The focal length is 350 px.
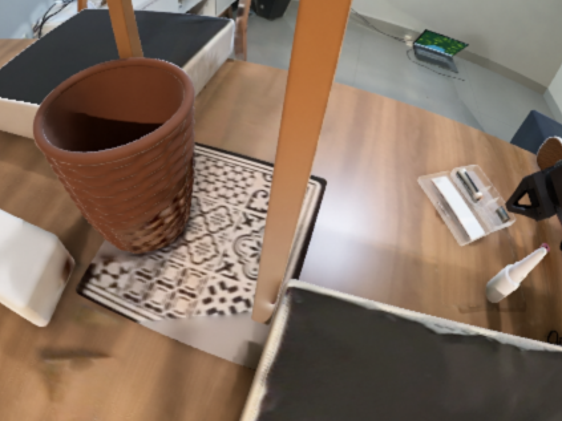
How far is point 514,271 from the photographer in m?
0.375

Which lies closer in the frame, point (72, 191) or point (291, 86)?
point (291, 86)

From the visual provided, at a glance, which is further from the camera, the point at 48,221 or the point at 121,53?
the point at 48,221

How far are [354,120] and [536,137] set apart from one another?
57.22 inches

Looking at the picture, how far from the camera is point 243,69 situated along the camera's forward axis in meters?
0.688

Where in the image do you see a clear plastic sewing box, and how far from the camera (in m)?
(443, 189), 0.529 m

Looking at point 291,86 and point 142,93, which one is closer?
point 291,86

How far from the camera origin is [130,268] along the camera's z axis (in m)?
0.398

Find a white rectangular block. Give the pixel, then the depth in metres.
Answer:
[15,274], 0.302 metres

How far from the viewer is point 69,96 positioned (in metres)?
0.319

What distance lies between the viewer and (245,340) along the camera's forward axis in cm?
36.5

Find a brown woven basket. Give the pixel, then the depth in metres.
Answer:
(96, 120), 0.369 metres

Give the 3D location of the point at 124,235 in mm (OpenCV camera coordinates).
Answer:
(-168, 27, 351)

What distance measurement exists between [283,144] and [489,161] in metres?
0.602

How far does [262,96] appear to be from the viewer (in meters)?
0.635

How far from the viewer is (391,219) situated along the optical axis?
491mm

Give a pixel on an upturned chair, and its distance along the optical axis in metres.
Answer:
(178, 39), 0.581 metres

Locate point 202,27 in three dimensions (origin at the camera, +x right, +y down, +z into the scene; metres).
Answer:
(-0.152, -0.363, 0.619)

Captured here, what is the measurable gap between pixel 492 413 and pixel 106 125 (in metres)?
0.523

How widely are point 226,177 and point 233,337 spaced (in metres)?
0.233

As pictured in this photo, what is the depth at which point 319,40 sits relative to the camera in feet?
0.427
